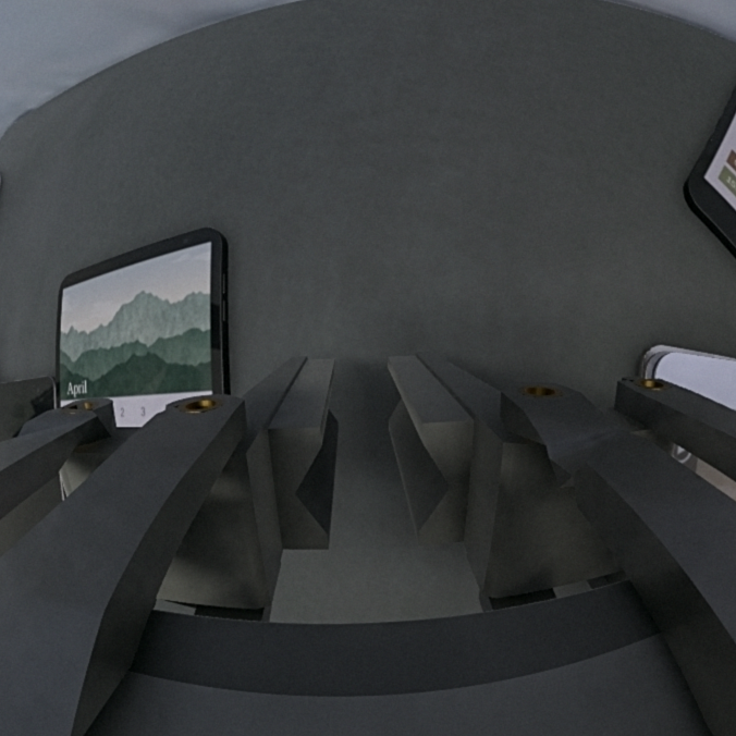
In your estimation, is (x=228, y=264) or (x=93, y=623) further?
(x=228, y=264)

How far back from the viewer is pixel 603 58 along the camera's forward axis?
14.5 cm

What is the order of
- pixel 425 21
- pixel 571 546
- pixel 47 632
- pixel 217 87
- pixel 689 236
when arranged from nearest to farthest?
pixel 47 632 < pixel 571 546 < pixel 689 236 < pixel 425 21 < pixel 217 87

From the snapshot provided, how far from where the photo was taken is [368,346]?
163mm

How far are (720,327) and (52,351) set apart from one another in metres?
0.37

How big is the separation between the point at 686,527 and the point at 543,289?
0.15 metres

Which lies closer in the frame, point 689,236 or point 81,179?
point 689,236

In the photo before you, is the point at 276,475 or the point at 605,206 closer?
the point at 276,475

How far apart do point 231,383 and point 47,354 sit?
156mm

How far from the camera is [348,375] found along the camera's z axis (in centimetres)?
16.4

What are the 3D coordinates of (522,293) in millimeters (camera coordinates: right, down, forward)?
(62, -30, 151)

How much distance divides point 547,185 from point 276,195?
0.12 metres

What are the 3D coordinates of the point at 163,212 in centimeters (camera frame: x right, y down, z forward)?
(-11.2, -8.7, 19.2)

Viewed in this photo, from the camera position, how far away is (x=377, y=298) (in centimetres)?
16.4

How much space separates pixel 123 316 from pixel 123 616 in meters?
0.21

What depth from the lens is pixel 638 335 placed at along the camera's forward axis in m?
0.14

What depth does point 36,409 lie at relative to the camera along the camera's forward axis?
201 millimetres

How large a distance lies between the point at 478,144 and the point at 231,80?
0.502 ft

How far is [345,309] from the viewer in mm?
166

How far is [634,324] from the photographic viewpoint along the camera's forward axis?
0.14 meters

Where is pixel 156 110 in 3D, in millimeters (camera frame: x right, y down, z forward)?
(-136, -172, 202)

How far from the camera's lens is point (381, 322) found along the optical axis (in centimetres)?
16.3

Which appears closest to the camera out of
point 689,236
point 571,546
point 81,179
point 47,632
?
point 47,632
